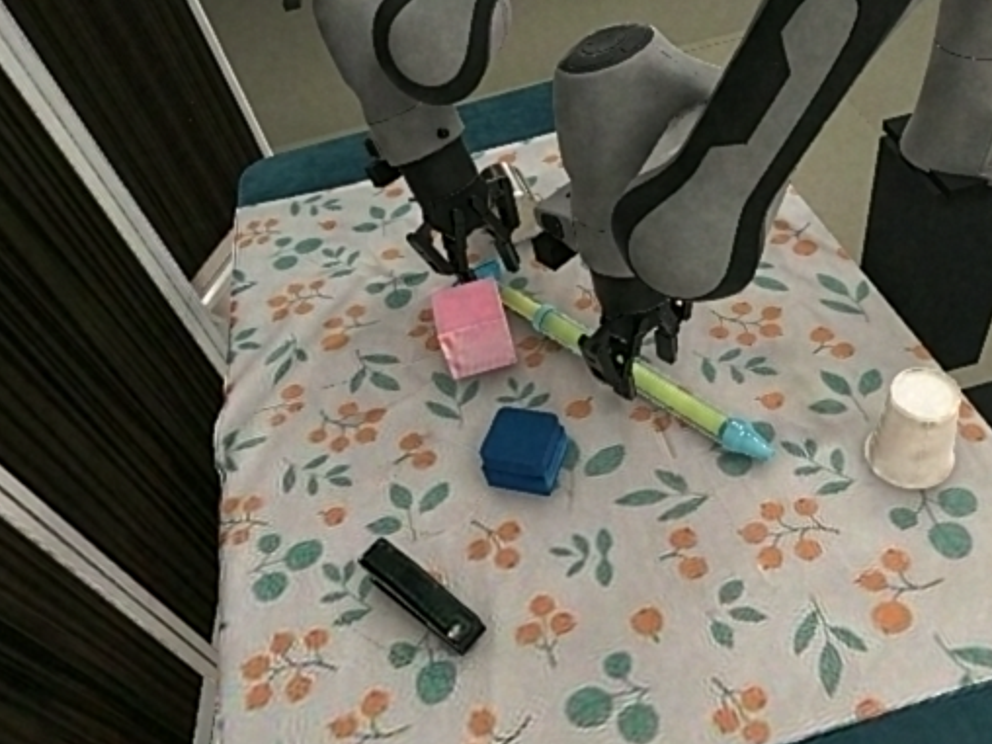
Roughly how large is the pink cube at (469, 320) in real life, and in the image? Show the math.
True size ≈ 9.5 cm
Endpoints: (460, 285), (483, 370)
Size in the image = √((483 − 460)² + (370 − 285)²) = 88 px
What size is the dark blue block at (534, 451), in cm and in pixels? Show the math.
True size ≈ 8.0 cm
Endpoints: (482, 442), (564, 457)
Size in the image = √((564 − 482)² + (457 − 442)²) = 83 px
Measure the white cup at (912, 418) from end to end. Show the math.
True size ≈ 10.7 cm
Endpoints: (906, 488), (918, 367)
Size in the image = √((918 − 906)² + (488 − 367)²) = 122 px
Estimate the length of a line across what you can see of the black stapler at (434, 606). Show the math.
True size ≈ 12.1 cm
Endpoints: (367, 550), (476, 641)
Size in the image = √((476 − 367)² + (641 − 550)²) = 142 px
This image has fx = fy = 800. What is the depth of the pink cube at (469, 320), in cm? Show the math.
Depth = focal length × true size / size in the image = 800 × 9.5 / 88 = 86.4 cm
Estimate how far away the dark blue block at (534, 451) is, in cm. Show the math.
Depth = focal length × true size / size in the image = 800 × 8.0 / 83 = 77.1 cm
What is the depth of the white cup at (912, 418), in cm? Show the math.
Depth = focal length × true size / size in the image = 800 × 10.7 / 122 = 70.2 cm
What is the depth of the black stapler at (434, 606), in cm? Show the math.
Depth = focal length × true size / size in the image = 800 × 12.1 / 142 = 68.2 cm
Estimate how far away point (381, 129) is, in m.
0.797
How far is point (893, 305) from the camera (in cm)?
114.6
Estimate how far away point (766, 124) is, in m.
0.430
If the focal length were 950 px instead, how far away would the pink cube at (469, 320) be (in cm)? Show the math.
Depth = focal length × true size / size in the image = 950 × 9.5 / 88 = 102.6 cm
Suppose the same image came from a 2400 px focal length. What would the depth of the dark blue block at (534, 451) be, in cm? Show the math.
Depth = focal length × true size / size in the image = 2400 × 8.0 / 83 = 231.3 cm
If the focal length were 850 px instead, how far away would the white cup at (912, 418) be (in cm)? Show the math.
Depth = focal length × true size / size in the image = 850 × 10.7 / 122 = 74.5 cm
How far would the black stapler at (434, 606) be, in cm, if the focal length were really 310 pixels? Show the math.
Depth = focal length × true size / size in the image = 310 × 12.1 / 142 = 26.4 cm
